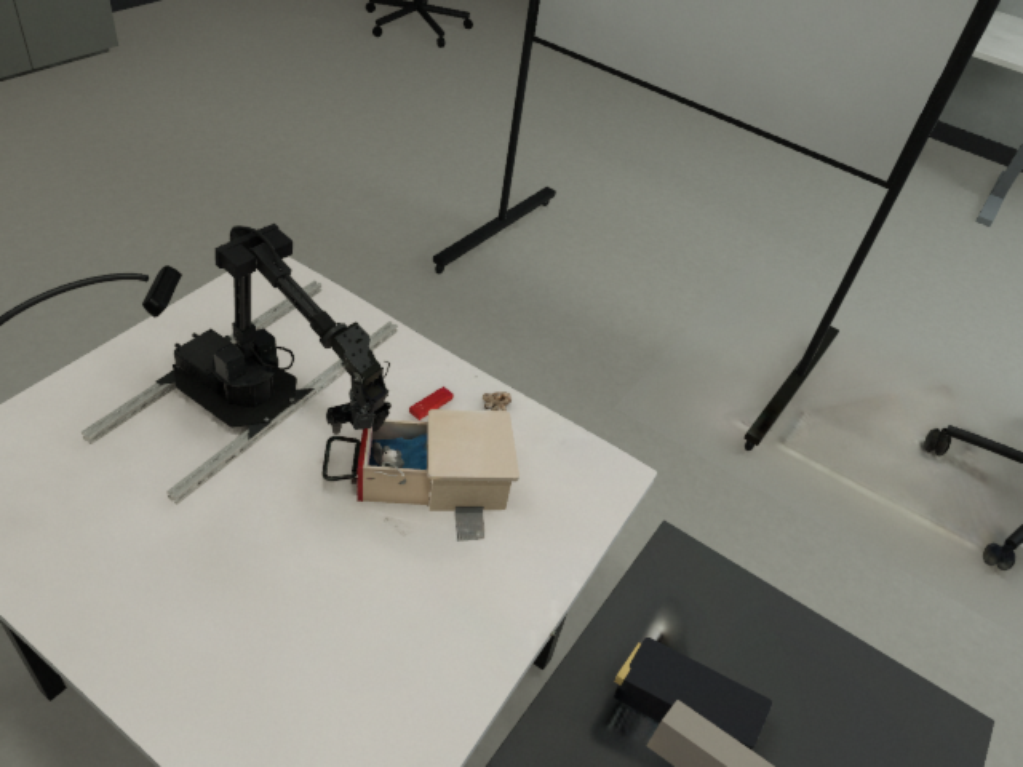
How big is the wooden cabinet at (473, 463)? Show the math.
Real span: about 16.7 cm
Edge pixels: (473, 411), (473, 506)
Apparent span = 506 - 411 = 95 px
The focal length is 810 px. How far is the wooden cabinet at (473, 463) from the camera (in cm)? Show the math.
Depth = focal length * real span / apparent span = 810 * 16.7 / 95 = 142.4 cm
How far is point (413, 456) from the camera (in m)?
1.409
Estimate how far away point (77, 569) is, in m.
1.228
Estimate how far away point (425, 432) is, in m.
1.432
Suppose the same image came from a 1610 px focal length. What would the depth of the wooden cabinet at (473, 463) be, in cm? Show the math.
Depth = focal length * real span / apparent span = 1610 * 16.7 / 95 = 283.0 cm
